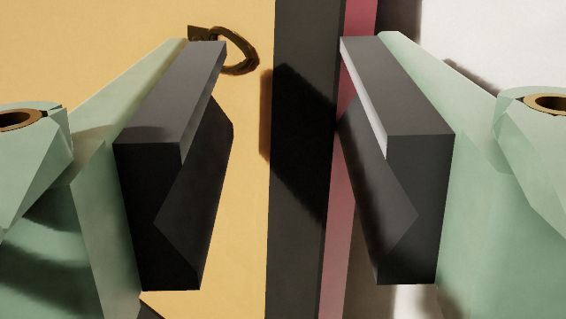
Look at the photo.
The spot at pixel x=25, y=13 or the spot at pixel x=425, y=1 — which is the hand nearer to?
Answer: The spot at pixel x=425, y=1.
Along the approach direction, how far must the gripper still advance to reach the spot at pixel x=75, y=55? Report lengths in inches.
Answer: About 3 inches.
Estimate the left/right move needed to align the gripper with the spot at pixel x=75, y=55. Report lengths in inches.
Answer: Left: 3 inches.
